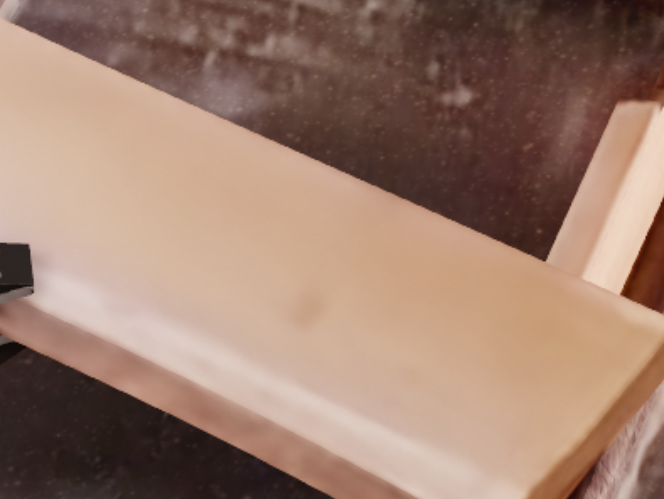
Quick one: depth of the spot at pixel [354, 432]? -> Approximately 1.36 meters.
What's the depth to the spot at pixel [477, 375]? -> About 1.37 meters.
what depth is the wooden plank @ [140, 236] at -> The depth is 1.46 meters.
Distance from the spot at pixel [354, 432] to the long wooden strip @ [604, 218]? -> About 0.23 meters apart.
